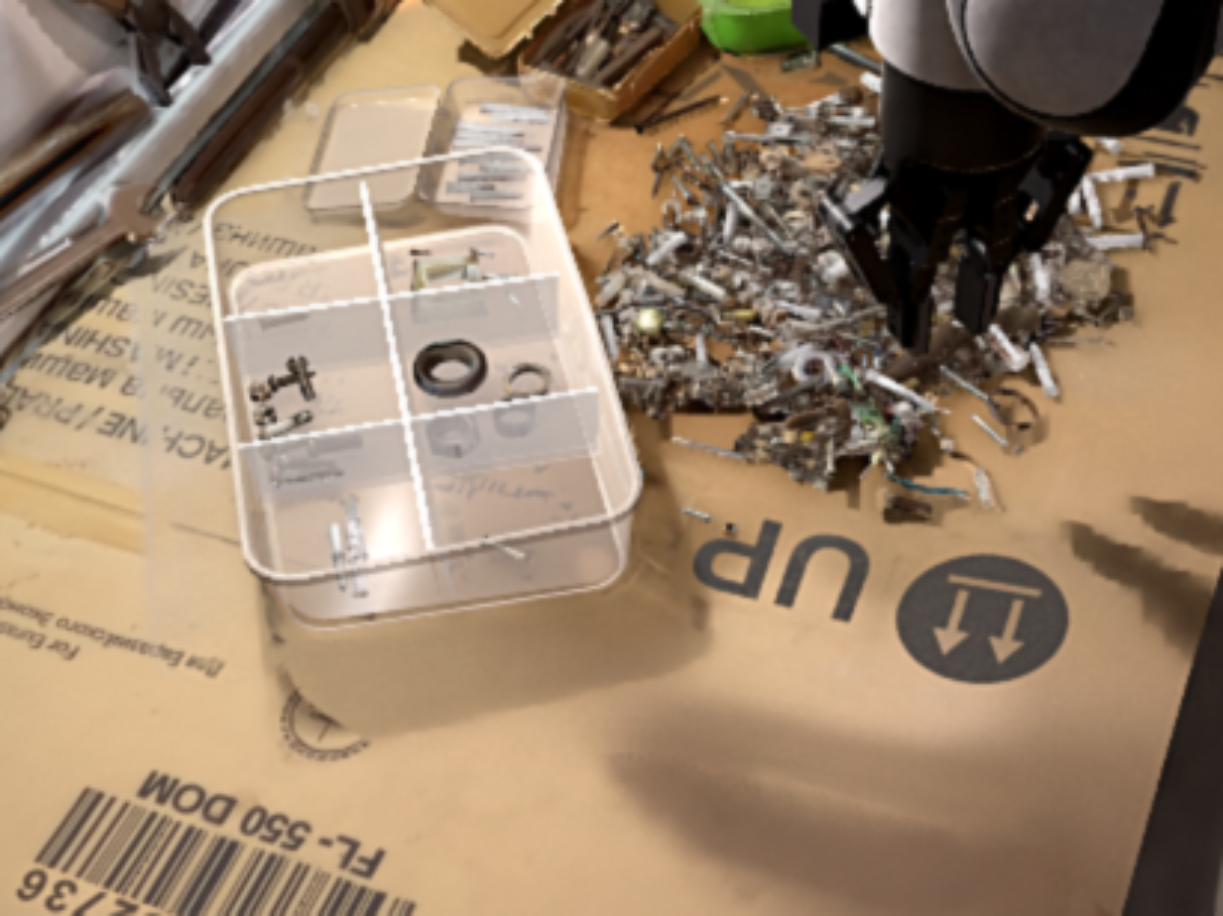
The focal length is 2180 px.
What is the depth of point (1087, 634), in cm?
102.0
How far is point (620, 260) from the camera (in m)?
1.232
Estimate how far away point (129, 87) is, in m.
1.301
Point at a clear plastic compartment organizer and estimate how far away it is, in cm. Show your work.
Position in the image: (551, 501)
Endpoints: (226, 419), (606, 358)
Apparent size = sqrt((606 - 226)^2 + (419 - 358)^2) = 385 px
True size ≈ 19.5 cm
Depth = focal length * true size / apparent size = 2180 * 19.5 / 385 = 110.4 cm
